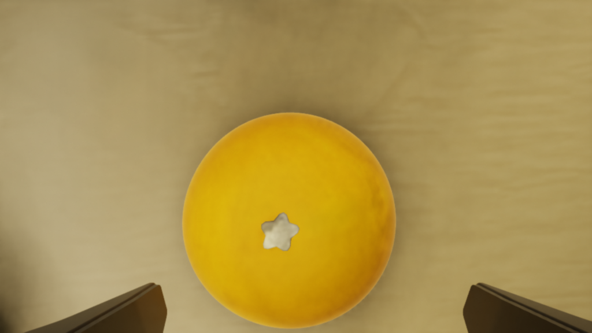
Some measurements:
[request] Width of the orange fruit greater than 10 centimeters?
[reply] No
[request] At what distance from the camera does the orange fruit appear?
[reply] 15.5 centimeters
